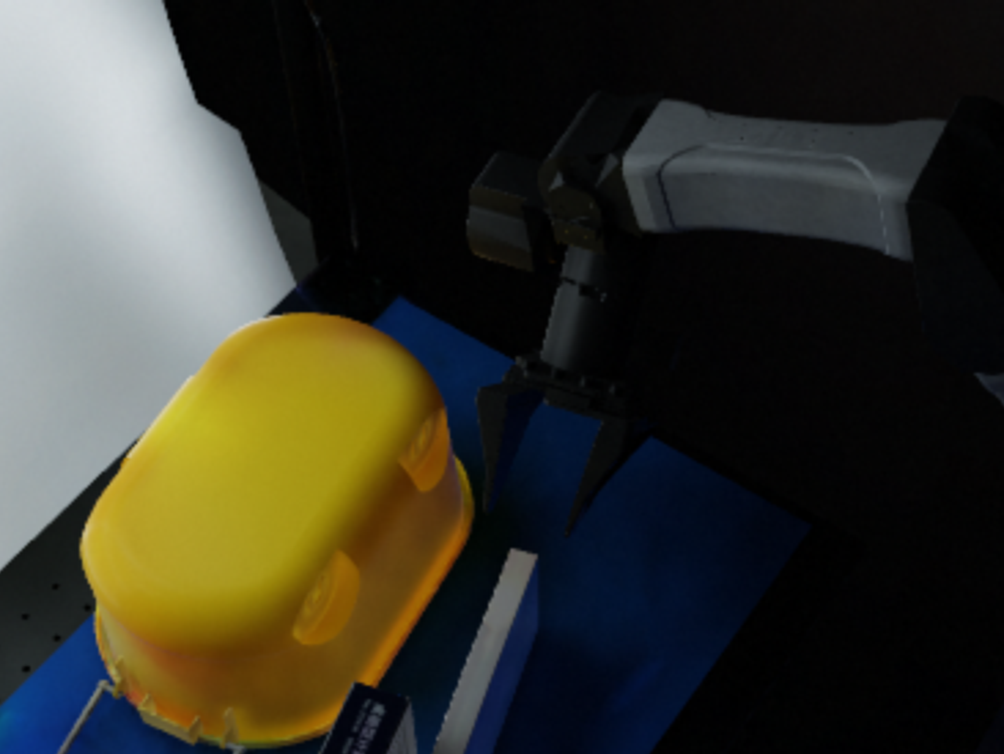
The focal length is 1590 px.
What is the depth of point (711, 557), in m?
1.172
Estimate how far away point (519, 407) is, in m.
1.050
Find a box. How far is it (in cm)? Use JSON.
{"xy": [486, 662], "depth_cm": 100.6}
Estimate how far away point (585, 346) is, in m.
1.025
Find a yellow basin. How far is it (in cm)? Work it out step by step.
Pixel: (294, 541)
Endpoints: (96, 502), (380, 679)
Apparent size = √((380 − 96)² + (679 − 502)²) = 335 px
Physical size ≈ 22.4 cm
Distance from the camera = focal length × physical size ÷ apparent size = 1590 × 22.4 ÷ 335 = 106.3 cm
